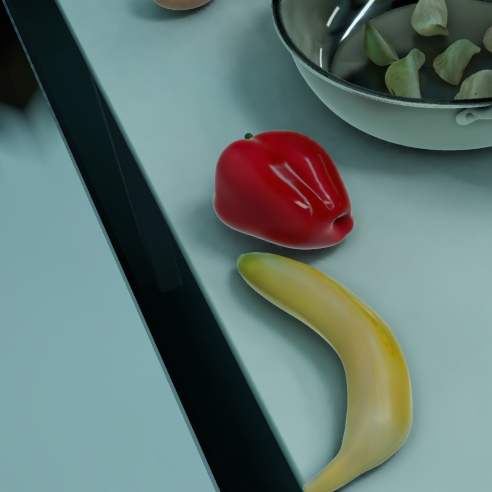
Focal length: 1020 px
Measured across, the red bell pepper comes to 3.5 inches.
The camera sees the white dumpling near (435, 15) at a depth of 33.1 inches.
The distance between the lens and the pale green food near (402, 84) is 30.9 inches.
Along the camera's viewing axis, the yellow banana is 24.9 inches out.
